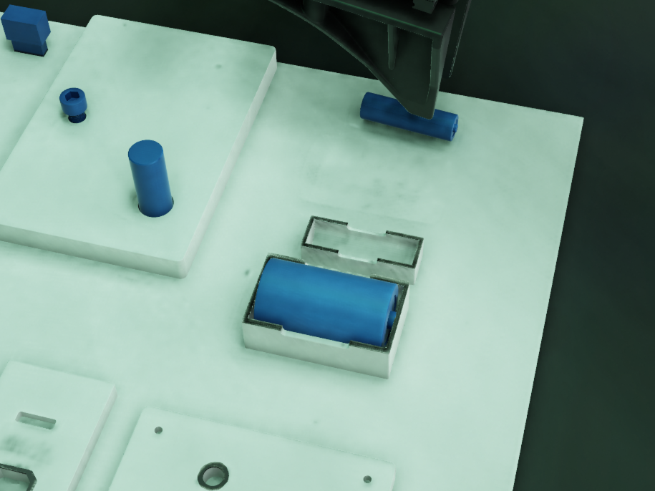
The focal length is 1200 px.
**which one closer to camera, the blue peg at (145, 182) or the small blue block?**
blue peg

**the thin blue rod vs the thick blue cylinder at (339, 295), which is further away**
thin blue rod

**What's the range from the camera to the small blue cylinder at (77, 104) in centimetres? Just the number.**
59.6

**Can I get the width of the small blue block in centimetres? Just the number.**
2.4

